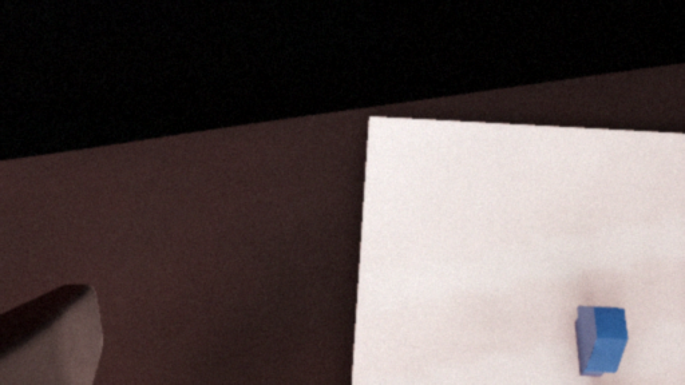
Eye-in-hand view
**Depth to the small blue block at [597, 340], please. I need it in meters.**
0.227 m.

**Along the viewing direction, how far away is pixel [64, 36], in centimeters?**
74.2 cm.

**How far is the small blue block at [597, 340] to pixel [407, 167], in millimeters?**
94 mm.

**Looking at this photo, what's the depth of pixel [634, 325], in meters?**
0.255 m.

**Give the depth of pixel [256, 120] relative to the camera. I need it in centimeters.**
92.6 cm.

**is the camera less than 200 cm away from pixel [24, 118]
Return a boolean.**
True

